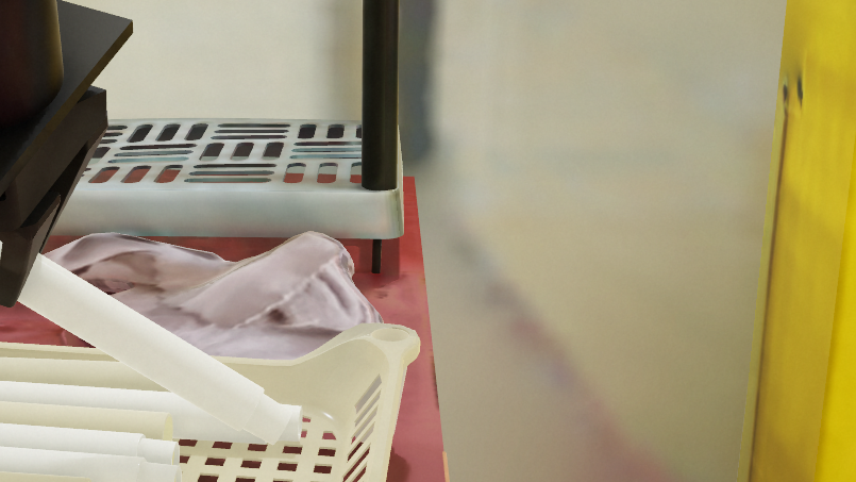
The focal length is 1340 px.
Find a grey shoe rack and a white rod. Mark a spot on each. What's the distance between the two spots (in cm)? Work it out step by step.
Grey shoe rack: at (385, 214), depth ≈ 80.9 cm
White rod: at (48, 300), depth ≈ 51.1 cm
Difference across the image ≈ 13.9 cm
Depth difference = 80.9 − 51.1 = 29.8 cm
Total distance = √(difference across the image² + depth difference²) = √(13.9² + 29.8²) = 32.9 cm
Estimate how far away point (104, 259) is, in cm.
78.6
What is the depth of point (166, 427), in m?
0.566
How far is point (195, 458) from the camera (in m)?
0.561
